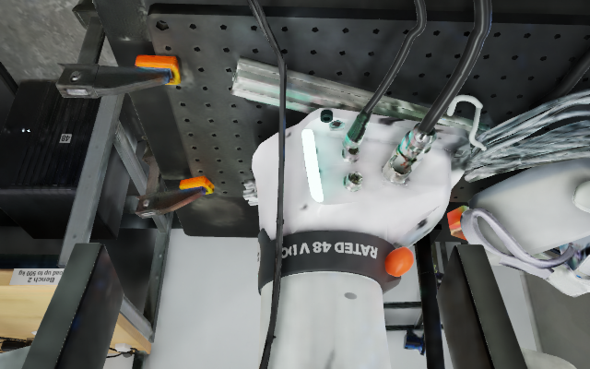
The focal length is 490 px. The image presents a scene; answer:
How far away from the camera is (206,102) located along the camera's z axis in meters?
0.49

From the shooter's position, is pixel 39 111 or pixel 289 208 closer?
pixel 289 208

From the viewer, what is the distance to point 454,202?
692 millimetres

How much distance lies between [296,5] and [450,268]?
13.13 inches

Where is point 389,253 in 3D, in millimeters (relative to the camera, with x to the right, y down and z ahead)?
(84, 61, 442)

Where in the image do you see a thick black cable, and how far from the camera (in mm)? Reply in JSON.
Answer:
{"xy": [464, 65], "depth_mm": 372}

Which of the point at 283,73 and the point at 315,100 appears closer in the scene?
the point at 283,73

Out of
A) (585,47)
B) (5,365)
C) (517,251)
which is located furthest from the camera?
(517,251)

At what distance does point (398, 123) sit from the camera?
45.6cm

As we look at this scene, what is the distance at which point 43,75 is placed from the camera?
1714mm

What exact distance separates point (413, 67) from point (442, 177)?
0.344 ft

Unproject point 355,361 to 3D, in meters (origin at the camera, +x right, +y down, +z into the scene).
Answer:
(0.046, 0.133, 0.373)

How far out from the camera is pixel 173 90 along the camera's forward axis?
0.48m

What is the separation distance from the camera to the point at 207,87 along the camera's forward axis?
47.4cm

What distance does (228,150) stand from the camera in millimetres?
566

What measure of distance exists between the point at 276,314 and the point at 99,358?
29.2 cm

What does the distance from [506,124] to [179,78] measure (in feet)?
1.06

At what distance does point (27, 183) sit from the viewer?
1.50 m
